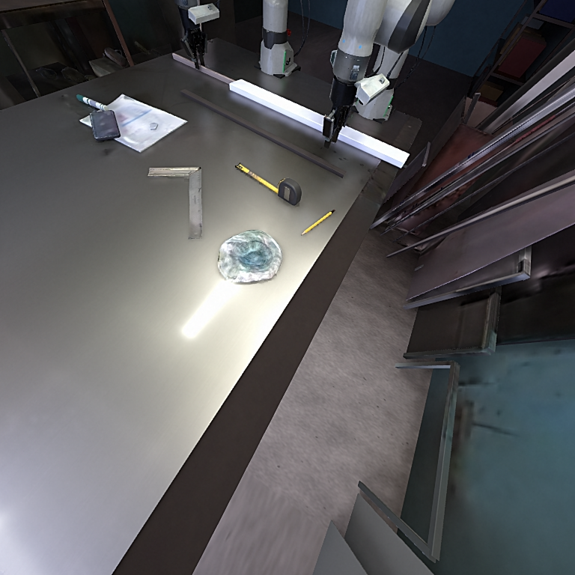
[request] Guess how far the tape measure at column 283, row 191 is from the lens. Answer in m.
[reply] 0.624 m
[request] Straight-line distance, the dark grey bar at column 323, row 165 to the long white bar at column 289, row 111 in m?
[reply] 0.352 m
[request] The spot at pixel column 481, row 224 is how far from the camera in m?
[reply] 1.226 m
